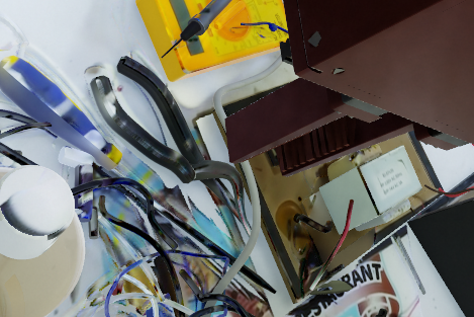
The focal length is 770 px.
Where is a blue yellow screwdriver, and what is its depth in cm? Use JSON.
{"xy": [29, 93], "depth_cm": 48.6}
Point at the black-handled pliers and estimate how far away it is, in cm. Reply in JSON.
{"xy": [201, 169], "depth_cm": 55.5}
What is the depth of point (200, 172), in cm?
55.5
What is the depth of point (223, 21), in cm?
59.1
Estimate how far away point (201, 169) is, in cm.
55.5
